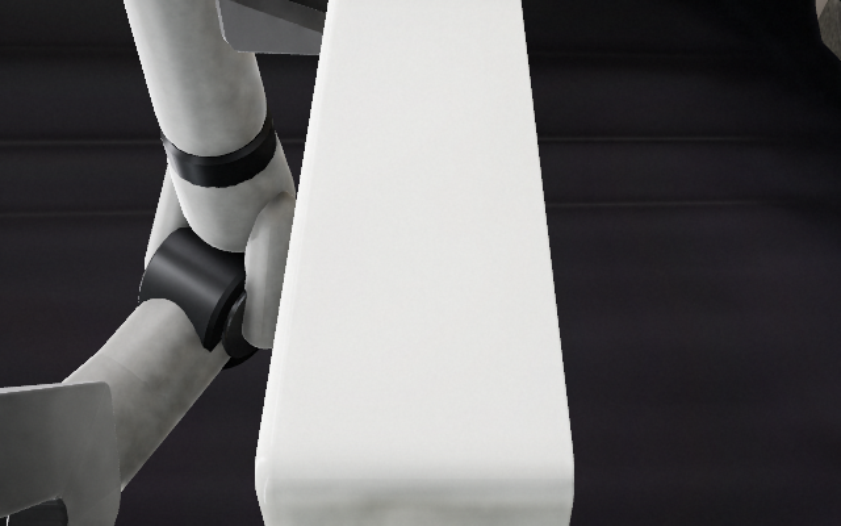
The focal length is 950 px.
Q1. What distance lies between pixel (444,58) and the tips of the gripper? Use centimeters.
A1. About 4.3 cm straight-line.

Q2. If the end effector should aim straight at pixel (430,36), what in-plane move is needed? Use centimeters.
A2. Roughly 0.7 cm to the left and 4.1 cm up.

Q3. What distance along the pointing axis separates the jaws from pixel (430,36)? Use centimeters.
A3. Around 2.1 cm to go.

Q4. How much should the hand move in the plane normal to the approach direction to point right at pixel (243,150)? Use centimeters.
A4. The sideways and vertical offset from the gripper's axis to pixel (243,150) is 10.7 cm to the left and 4.4 cm down.

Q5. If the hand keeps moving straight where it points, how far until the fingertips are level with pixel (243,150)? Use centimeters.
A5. 43.3 cm or so.

